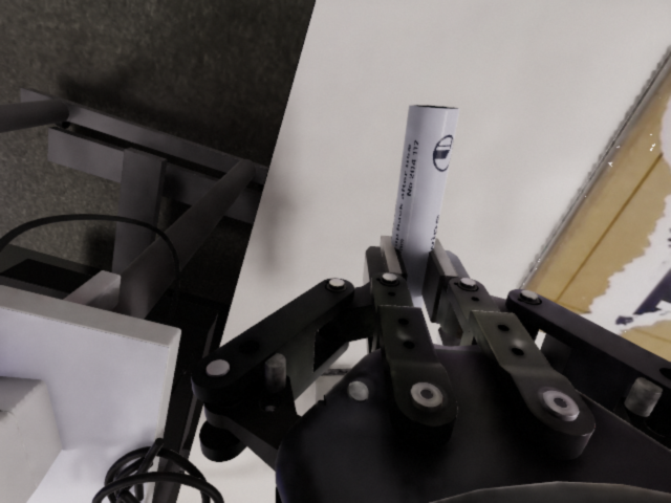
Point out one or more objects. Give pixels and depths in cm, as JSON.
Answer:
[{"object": "marker", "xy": [417, 230], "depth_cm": 14.6}]

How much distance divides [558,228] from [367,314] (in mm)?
181

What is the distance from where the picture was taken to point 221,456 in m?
0.09

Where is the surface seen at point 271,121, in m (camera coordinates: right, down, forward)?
(-0.162, -0.327, 0.898)

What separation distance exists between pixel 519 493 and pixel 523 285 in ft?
0.79

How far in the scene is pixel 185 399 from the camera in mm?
957

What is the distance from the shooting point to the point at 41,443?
0.26 meters

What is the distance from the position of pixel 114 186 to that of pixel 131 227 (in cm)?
18.7

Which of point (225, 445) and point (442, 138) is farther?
point (442, 138)

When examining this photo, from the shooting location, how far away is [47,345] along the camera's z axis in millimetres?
250

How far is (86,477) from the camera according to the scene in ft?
1.00

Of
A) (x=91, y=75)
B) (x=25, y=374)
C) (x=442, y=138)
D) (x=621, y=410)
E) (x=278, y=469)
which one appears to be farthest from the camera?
(x=91, y=75)

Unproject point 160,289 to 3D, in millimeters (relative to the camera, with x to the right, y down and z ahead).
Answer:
(-190, 42, 390)

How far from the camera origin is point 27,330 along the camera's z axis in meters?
0.24

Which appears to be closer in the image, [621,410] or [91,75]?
[621,410]

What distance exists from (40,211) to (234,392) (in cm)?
121.0

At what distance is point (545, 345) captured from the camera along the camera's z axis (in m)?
0.12

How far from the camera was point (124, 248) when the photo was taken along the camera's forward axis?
0.88m
